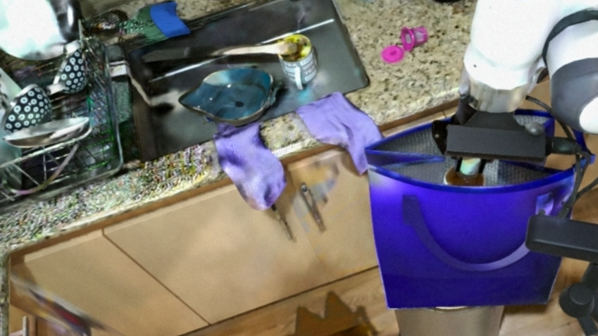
the rubber glove seen at x=256, y=172 camera range: 116 cm.
real width of the blue bowl seen at x=213, y=97: 17 cm.
nearest pick (the shiny metal kitchenware seen at x=40, y=133, the blue bowl seen at x=213, y=97): The shiny metal kitchenware.
the rubber glove seen at x=256, y=172 est. width: 10 cm.
real distance the shiny metal kitchenware seen at x=40, y=133 to the rubber glove seen at x=256, y=172: 43 cm.
